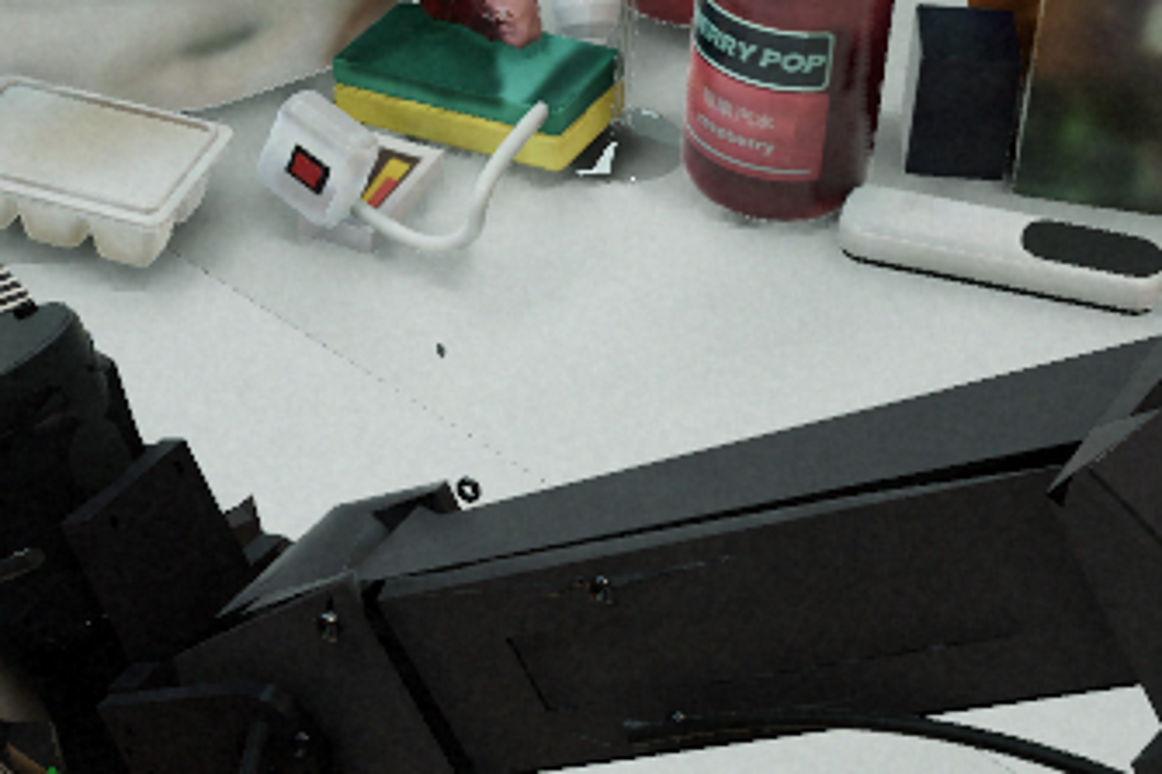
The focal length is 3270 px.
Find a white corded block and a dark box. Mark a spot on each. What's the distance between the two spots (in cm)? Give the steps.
White corded block: at (331, 164), depth ≈ 130.6 cm
Dark box: at (962, 133), depth ≈ 138.5 cm
Offset in the image plane ≈ 26.2 cm
Depth offset = 138.5 − 130.6 = 7.9 cm
Distance = √(offset in the image plane² + depth offset²) = √(26.2² + 7.9²) = 27.4 cm
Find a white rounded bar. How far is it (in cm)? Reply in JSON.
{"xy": [886, 223], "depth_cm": 133.7}
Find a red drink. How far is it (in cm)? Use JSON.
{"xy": [747, 116], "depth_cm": 133.0}
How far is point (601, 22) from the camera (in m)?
1.43
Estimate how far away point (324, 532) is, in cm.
71.9
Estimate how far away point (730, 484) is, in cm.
62.8
